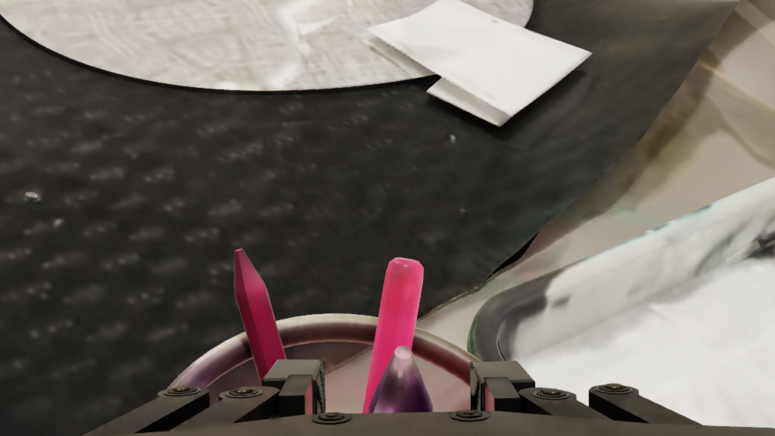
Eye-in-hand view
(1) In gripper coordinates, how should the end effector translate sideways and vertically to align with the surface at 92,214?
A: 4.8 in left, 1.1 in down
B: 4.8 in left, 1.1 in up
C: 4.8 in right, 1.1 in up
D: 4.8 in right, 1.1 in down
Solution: B
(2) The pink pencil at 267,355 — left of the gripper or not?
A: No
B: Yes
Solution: B
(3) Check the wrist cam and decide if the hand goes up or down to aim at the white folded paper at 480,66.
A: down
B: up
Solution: B
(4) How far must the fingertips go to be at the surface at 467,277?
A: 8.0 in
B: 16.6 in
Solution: A
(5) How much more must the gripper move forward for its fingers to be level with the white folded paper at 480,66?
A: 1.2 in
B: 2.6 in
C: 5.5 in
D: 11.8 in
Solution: D
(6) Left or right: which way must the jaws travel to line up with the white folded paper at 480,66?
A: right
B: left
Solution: A
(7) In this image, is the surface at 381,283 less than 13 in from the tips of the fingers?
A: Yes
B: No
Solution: A
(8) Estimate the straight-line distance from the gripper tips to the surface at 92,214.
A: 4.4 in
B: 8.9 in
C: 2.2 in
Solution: B
